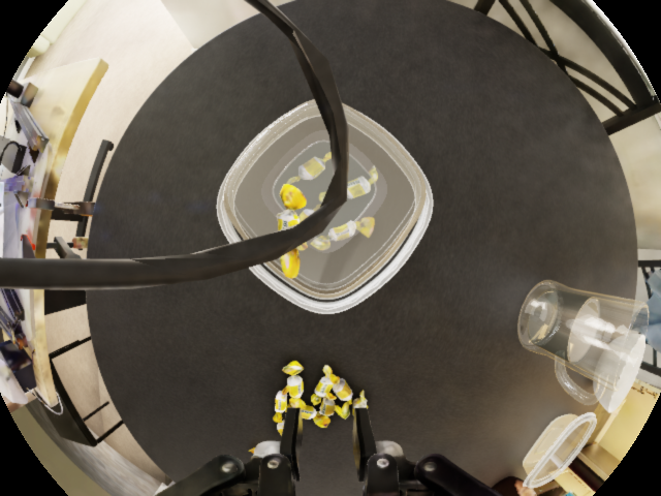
<question>What's the depth of the yellow wrapped candy at (292, 204) in this frame, in centimetres? Roughly is fine.</question>
<answer>Approx. 16 cm.</answer>
<question>From the camera, how far is the spot at (321, 44), in centimetres? Roughly is fine.</question>
<answer>Approx. 22 cm.</answer>
<question>Of the clear glass mug at (568, 315) and the spot at (122, 176), which one is farther from the camera?</question>
<answer>The spot at (122, 176).</answer>
